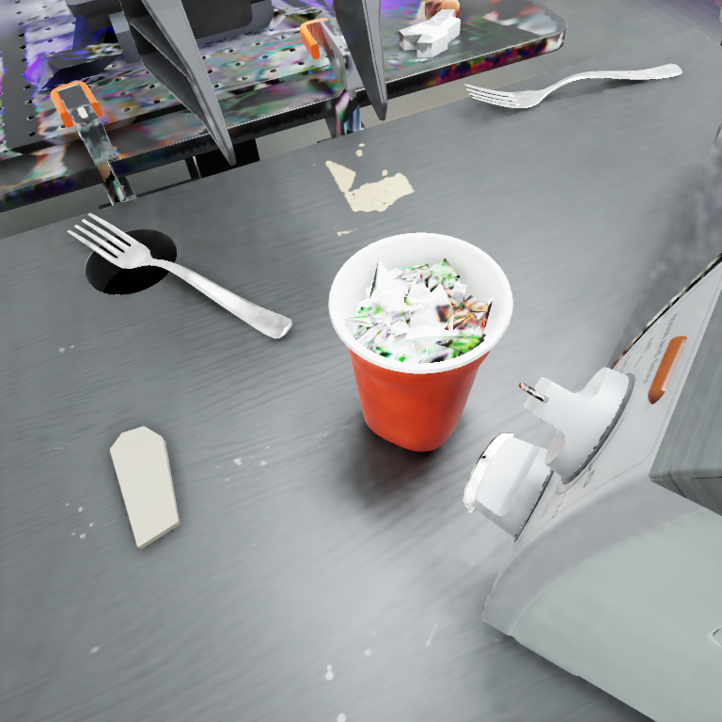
1. How far does the camera sit from the beige block at (151, 494)?
325 millimeters
2. i need the depth for the silver fork at (280, 326)
387 millimeters
3. what is distance of pixel (461, 659) to the camera
275 millimeters
4. What's the distance to pixel (106, 229) from the camera position?
457 millimeters
5. What is the distance between the silver fork at (280, 326) and the beige block at (151, 494), measured point to point?
124 millimeters
